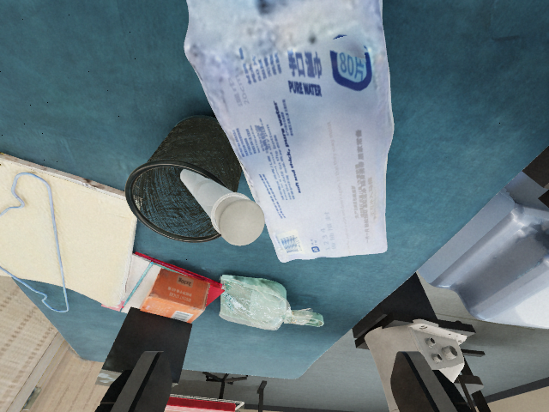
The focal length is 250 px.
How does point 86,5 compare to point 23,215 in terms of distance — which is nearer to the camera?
point 86,5

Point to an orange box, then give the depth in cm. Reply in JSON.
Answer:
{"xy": [185, 289], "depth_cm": 40.5}

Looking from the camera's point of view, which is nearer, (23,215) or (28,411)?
(23,215)

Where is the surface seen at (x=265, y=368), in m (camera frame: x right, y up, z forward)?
(-0.030, -0.534, 0.812)

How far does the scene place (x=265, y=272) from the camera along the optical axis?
441 mm

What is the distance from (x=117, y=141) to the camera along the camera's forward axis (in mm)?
276

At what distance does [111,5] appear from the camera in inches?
7.75

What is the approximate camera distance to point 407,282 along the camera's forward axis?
623 millimetres

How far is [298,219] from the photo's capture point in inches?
8.10

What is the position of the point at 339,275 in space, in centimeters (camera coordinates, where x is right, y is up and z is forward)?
(11.6, -12.5, 44.1)

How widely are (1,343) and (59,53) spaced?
804 millimetres

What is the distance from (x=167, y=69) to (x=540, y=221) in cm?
58.1

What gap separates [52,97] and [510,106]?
44.9 cm

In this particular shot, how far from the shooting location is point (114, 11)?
0.199m

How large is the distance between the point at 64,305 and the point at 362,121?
0.707 meters

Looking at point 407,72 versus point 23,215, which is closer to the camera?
point 407,72

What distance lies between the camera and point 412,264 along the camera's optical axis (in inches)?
16.27

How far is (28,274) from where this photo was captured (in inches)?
17.72
